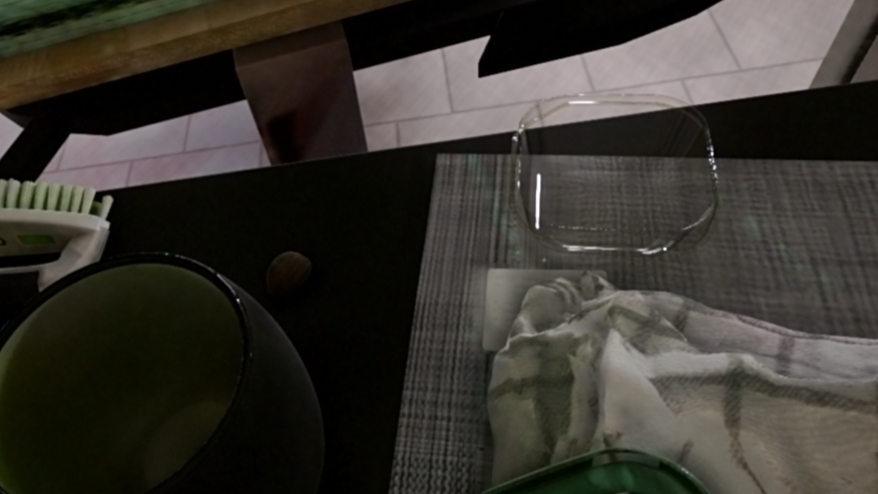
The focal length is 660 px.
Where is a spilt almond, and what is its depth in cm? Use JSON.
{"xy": [284, 275], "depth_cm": 32.8}
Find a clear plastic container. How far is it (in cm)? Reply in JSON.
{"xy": [675, 205], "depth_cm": 32.0}
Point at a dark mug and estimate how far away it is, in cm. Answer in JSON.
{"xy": [120, 381], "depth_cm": 27.1}
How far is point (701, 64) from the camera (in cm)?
142.3
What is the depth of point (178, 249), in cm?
36.0
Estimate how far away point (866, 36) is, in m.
0.629
